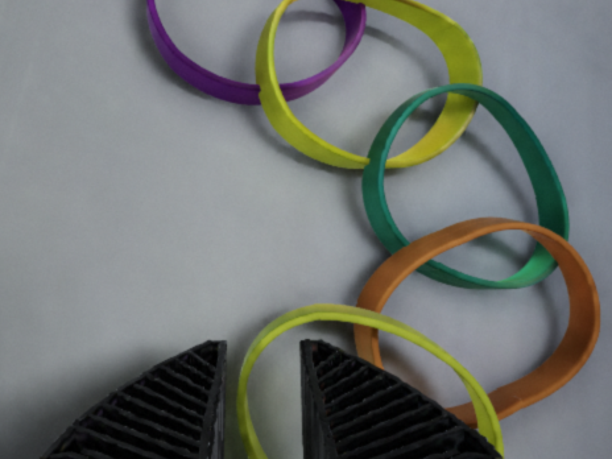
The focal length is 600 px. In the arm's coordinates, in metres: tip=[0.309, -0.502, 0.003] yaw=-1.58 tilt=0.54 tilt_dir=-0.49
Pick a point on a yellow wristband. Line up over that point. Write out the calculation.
Yellow wristband: at (352, 313)
Going straight down, the gripper lands at: (242, 389)
Error right in the image ≈ 0.027 m
Error up in the image ≈ 0.018 m
Image right, in the arm's axes = (cos(yaw), sin(yaw)) = (cos(-1.58), sin(-1.58)) = (-0.009, -1.000)
Image up, in the arm's axes = (-sin(yaw), cos(yaw)) = (1.000, -0.009)
Move = error right × image right + error up × image up = 0.027 × (-0.009, -1.000) + 0.018 × (1.000, -0.009) = (0.018, -0.027) m
Goal = tip + move = (0.309, -0.502) + (0.018, -0.027) = (0.327, -0.529) m
Distance to move = √(0.018² + (-0.027)²) = 0.032 m
Lined up before the move (within 0.02 m)? 0.032 ≥ 0.02, so no
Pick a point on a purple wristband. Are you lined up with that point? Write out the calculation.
Purple wristband: at (216, 83)
Going straight down, the gripper lands at: (242, 389)
Error right in the image ≈ -0.008 m
Error up in the image ≈ 0.085 m
Image right, in the arm's axes = (cos(yaw), sin(yaw)) = (cos(-1.58), sin(-1.58)) = (-0.009, -1.000)
Image up, in the arm's axes = (-sin(yaw), cos(yaw)) = (1.000, -0.009)
Move = error right × image right + error up × image up = -0.008 × (-0.009, -1.000) + 0.085 × (1.000, -0.009) = (0.085, 0.007) m
Goal = tip + move = (0.309, -0.502) + (0.085, 0.007) = (0.394, -0.495) m
Distance to move = √(0.085² + 0.007²) = 0.085 m
Lined up (within 0.02 m)? 0.085 ≥ 0.02, so no
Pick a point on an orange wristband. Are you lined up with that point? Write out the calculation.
Orange wristband: at (581, 276)
Going straight down, the gripper lands at: (242, 389)
Error right in the image ≈ 0.105 m
Error up in the image ≈ 0.031 m
Image right, in the arm's axes = (cos(yaw), sin(yaw)) = (cos(-1.58), sin(-1.58)) = (-0.009, -1.000)
Image up, in the arm's axes = (-sin(yaw), cos(yaw)) = (1.000, -0.009)
Move = error right × image right + error up × image up = 0.105 × (-0.009, -1.000) + 0.031 × (1.000, -0.009) = (0.030, -0.105) m
Goal = tip + move = (0.309, -0.502) + (0.030, -0.105) = (0.339, -0.607) m
Distance to move = √(0.030² + (-0.105)²) = 0.109 m
Lined up (within 0.02 m)? 0.109 ≥ 0.02, so no
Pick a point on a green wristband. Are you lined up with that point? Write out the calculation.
Green wristband: at (546, 198)
Going straight down, the gripper lands at: (242, 389)
Error right in the image ≈ 0.104 m
Error up in the image ≈ 0.058 m
Image right, in the arm's axes = (cos(yaw), sin(yaw)) = (cos(-1.58), sin(-1.58)) = (-0.009, -1.000)
Image up, in the arm's axes = (-sin(yaw), cos(yaw)) = (1.000, -0.009)
Move = error right × image right + error up × image up = 0.104 × (-0.009, -1.000) + 0.058 × (1.000, -0.009) = (0.057, -0.105) m
Goal = tip + move = (0.309, -0.502) + (0.057, -0.105) = (0.366, -0.607) m
Distance to move = √(0.057² + (-0.105)²) = 0.119 m
Lined up (within 0.02 m)? 0.119 ≥ 0.02, so no
